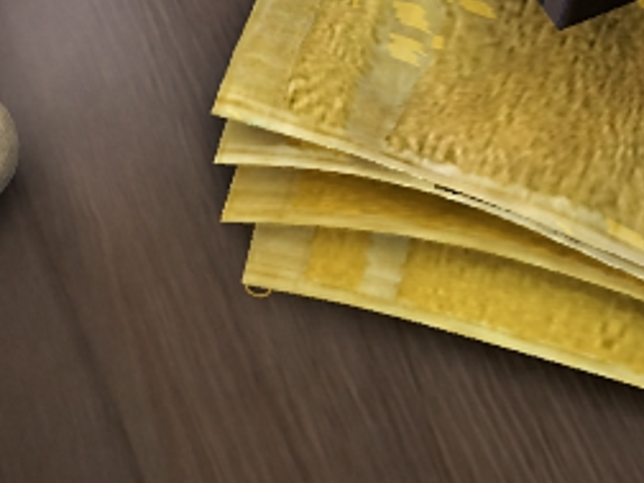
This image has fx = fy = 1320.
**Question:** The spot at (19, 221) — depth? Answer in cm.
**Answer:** 34.5

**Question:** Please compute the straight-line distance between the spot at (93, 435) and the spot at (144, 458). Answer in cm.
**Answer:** 1.5

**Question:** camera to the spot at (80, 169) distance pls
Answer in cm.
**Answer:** 34.7

